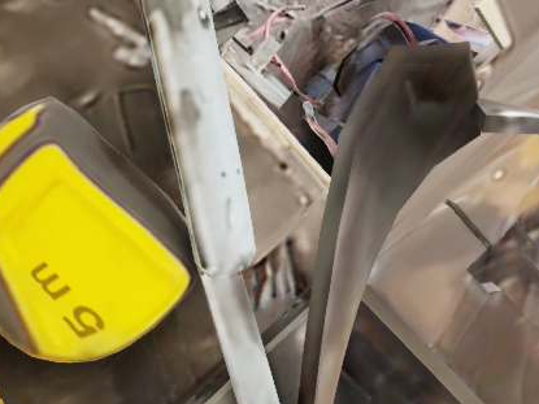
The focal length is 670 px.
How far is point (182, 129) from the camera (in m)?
0.22
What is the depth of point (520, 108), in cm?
12.9
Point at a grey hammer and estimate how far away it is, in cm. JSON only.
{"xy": [209, 221], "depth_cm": 23.1}
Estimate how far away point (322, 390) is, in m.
0.14
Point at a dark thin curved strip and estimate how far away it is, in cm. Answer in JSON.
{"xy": [422, 122], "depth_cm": 12.3}
